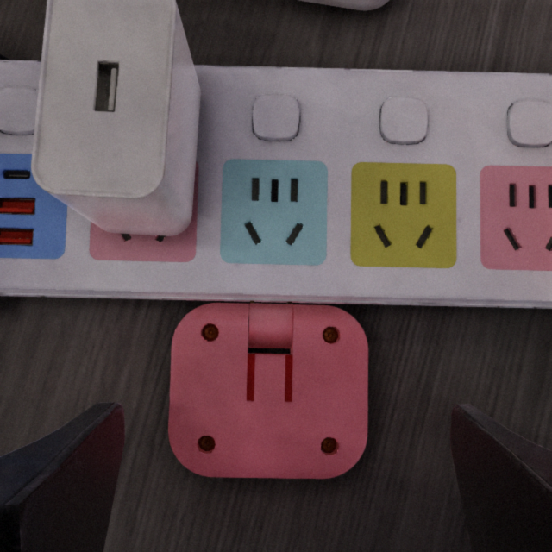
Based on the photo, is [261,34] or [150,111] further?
[261,34]

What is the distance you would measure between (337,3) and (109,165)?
0.420 ft

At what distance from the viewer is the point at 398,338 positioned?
0.24 meters

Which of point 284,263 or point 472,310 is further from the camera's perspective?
point 472,310

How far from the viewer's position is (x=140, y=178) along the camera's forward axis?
15.4 cm

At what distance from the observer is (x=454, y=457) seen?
17.3cm

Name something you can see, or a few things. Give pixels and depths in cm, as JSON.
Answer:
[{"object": "white usb charger", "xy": [88, 93], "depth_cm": 15.6}, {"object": "flat pink adapter", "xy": [219, 431], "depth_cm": 21.0}]

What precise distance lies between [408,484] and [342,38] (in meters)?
0.17

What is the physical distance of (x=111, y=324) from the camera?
23.7 centimetres

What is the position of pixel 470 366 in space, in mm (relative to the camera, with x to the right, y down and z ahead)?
(71, 33, 236)

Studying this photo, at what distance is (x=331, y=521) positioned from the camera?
9.09 inches

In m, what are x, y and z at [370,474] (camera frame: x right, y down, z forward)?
(0.034, 0.071, 0.232)

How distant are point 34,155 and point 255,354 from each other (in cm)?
9.5

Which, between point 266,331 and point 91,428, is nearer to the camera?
point 91,428

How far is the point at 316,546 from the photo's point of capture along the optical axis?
230mm

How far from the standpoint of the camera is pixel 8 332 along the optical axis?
236 millimetres

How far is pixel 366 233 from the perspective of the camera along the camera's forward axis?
0.21 metres

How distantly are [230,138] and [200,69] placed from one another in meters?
0.03
